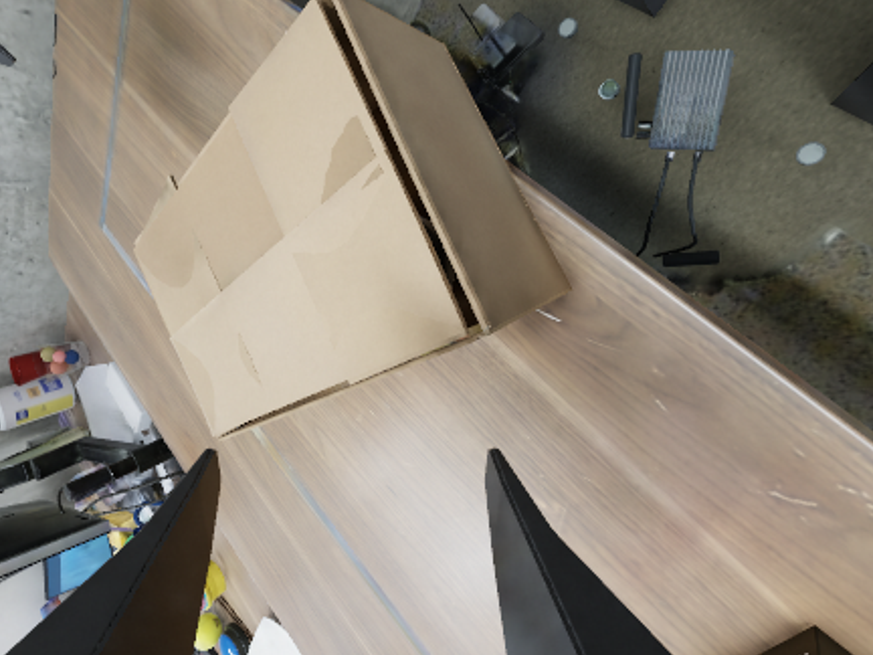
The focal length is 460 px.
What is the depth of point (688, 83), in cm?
65.4
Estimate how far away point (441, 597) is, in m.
0.478
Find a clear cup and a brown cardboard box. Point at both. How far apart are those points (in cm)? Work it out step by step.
Clear cup: pixel (61, 354), depth ≈ 109.5 cm
Brown cardboard box: pixel (257, 257), depth ≈ 32.6 cm
Gap in the image plane ≈ 68.4 cm
Depth gap = 109.5 - 32.6 = 76.9 cm
Straight-line distance = sqrt(gap in the image plane^2 + depth gap^2) = sqrt(68.4^2 + 76.9^2) = 102.9 cm
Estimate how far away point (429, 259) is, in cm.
23.4
